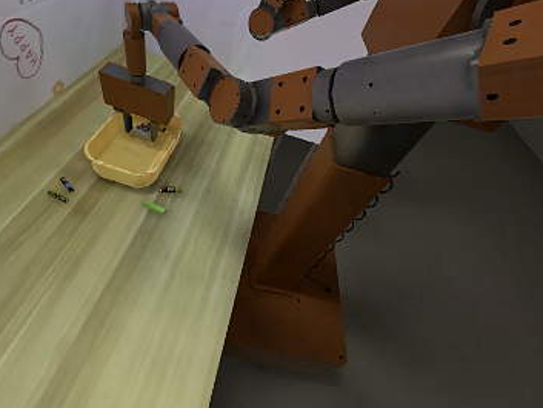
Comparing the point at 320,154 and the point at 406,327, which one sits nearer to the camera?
the point at 320,154

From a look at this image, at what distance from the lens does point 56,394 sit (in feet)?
1.306

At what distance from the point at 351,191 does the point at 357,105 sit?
0.426 m

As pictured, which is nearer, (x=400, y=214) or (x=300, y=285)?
(x=300, y=285)

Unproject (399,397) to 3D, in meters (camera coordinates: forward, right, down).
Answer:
(1.331, 0.509, 0.794)

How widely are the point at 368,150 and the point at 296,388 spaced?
103.1 cm

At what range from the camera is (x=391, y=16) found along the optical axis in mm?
500

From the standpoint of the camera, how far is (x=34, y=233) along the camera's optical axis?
0.508 m

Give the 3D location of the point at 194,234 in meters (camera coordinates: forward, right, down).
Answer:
(0.622, -0.174, 0.063)

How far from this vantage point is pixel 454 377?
4.834ft

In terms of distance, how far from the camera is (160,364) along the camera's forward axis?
0.466 m

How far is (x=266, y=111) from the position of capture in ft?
1.160

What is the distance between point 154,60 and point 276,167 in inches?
43.26

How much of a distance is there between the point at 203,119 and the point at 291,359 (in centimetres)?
86.6

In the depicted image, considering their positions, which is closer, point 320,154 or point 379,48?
point 379,48

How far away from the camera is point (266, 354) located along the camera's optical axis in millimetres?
1044

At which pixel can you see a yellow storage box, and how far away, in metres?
(126, 160), 0.674 metres

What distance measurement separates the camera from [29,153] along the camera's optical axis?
1.970ft
